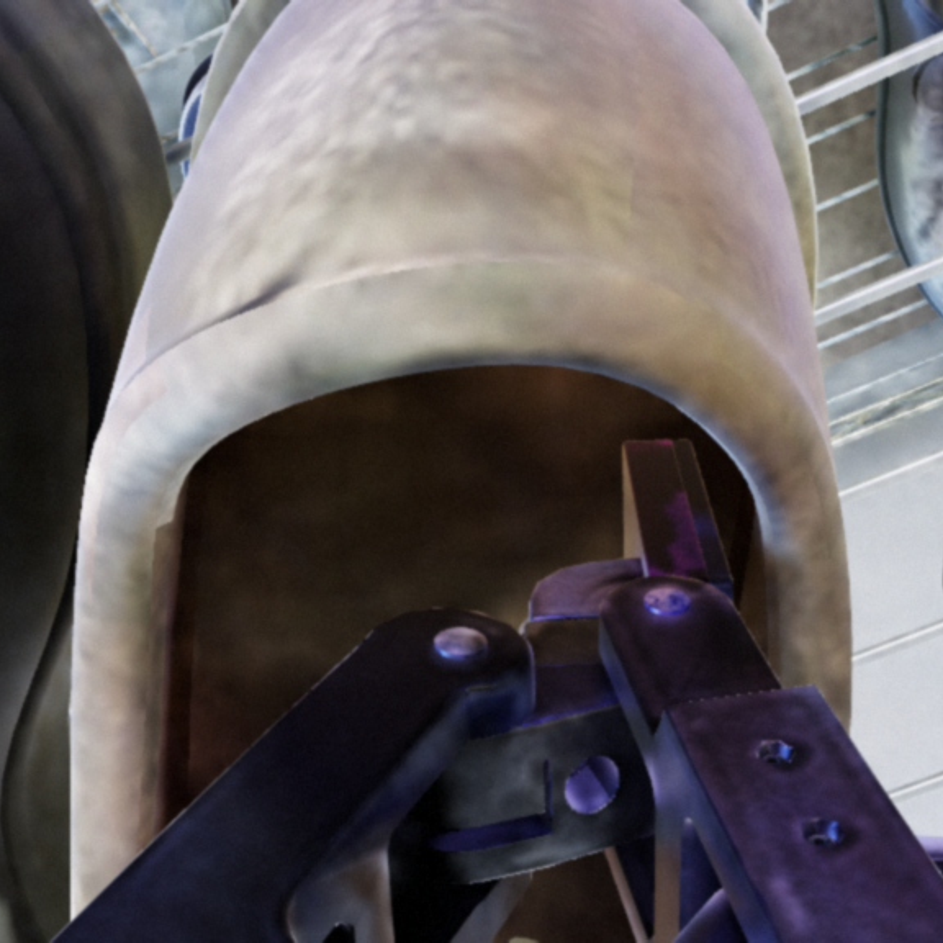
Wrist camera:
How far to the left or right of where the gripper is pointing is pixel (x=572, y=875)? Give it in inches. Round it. Left: 1 inch.
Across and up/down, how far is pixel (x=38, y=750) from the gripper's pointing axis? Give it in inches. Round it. Move 4 inches left and 2 inches down.
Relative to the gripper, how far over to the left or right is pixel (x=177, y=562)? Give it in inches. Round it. Left: 3 inches.
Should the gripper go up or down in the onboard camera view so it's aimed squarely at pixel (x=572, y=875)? Down.
